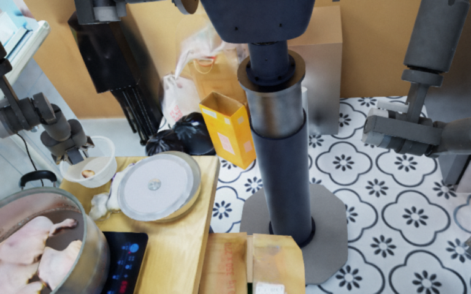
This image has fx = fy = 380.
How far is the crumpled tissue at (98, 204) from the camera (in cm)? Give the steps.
Actual size ≈ 7.8 cm
Endpoints: (98, 194), (100, 220)
Size in pixels = √((100 − 98)² + (220 − 194)²) = 26 px
Depth = focal length × actual size / size in pixels = 380 × 7.8 / 26 = 114.0 cm
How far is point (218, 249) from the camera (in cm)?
110.9
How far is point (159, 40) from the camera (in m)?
2.087
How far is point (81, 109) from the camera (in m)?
2.658
